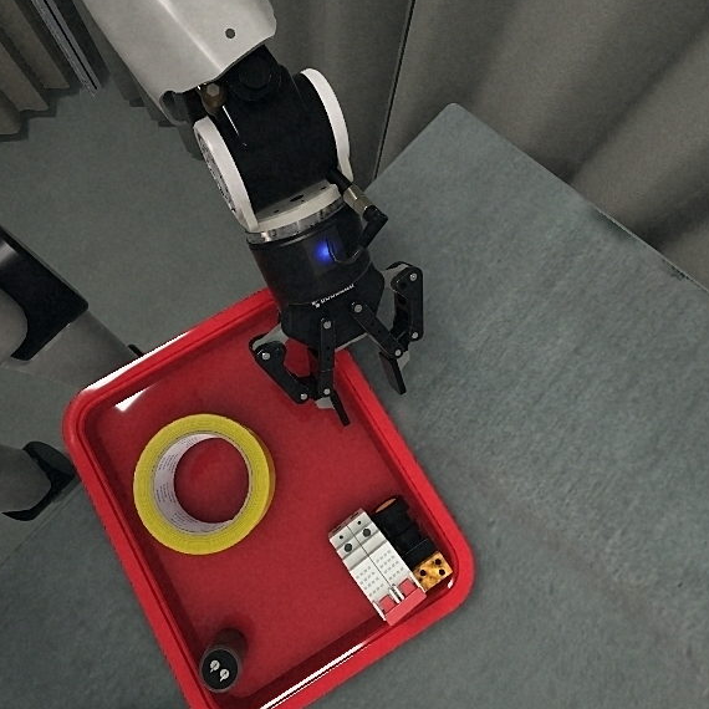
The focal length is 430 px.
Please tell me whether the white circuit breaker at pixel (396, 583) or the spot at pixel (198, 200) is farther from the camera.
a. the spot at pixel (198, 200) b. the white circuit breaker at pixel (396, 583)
a
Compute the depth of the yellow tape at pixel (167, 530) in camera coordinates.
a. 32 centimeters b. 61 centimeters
a
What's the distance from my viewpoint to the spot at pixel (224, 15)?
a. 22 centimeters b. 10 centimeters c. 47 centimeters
a
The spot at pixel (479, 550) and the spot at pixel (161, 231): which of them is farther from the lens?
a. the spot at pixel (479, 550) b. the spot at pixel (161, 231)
b
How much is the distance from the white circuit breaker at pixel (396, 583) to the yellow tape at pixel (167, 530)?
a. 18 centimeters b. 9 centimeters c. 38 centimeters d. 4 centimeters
a
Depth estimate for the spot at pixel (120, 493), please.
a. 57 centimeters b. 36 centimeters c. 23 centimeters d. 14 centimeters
b
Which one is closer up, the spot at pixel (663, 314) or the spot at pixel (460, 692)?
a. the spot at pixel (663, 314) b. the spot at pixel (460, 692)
b
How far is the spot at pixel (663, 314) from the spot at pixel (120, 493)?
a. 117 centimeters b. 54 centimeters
b
